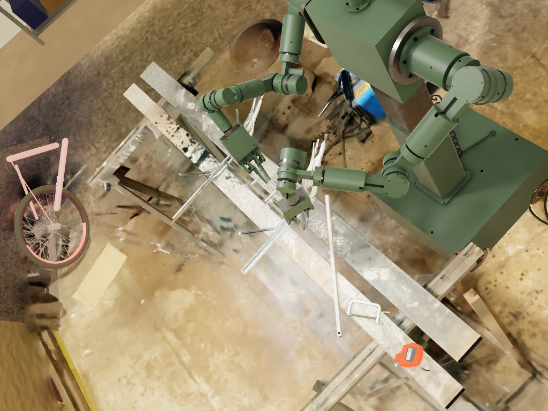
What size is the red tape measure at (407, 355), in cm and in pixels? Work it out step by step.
Real span ≈ 8.0 cm
Edge pixels: (395, 355), (423, 355)
Span in the image = 423 − 395 = 28 px
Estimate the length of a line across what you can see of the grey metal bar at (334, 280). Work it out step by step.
Real span ≈ 50.3 cm
Edge pixels: (327, 194), (340, 337)
Span in the image = √((340 − 327)² + (337 − 194)²) = 144 px
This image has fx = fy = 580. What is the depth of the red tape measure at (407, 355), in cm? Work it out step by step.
Depth = focal length × real span / span in the image = 580 × 8.0 / 28 = 165.7 cm
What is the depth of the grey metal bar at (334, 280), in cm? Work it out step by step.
Depth = focal length × real span / span in the image = 580 × 50.3 / 144 = 202.6 cm
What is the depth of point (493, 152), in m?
2.47
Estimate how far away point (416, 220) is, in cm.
249.7
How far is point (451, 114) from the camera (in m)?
1.45
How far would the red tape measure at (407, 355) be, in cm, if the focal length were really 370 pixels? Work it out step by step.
Depth = focal length × real span / span in the image = 370 × 8.0 / 28 = 105.7 cm
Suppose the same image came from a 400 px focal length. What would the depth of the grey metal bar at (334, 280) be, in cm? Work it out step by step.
Depth = focal length × real span / span in the image = 400 × 50.3 / 144 = 139.7 cm
